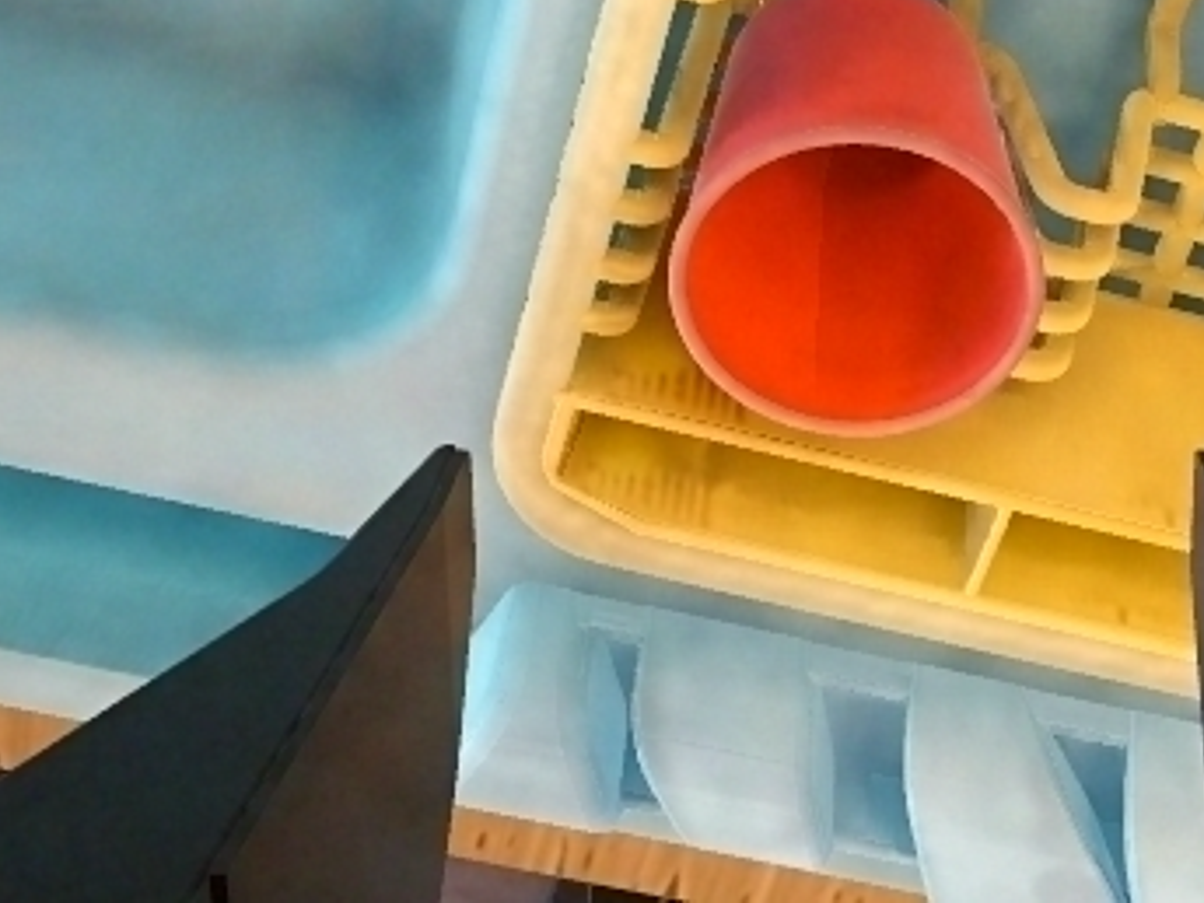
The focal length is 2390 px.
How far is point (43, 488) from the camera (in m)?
0.35
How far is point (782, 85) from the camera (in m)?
0.27
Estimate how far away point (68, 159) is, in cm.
31.3
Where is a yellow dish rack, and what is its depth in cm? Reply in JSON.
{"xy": [1104, 582], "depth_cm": 31.8}
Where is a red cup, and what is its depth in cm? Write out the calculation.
Location: (813, 201)
Opposite edges: (764, 3), (906, 429)
Size in the image = √((906 − 764)² + (429 − 3)²) = 449 px
Real size ≈ 5.6 cm
Distance = focal length × real size ÷ size in the image = 2390 × 5.6 ÷ 449 = 29.8 cm
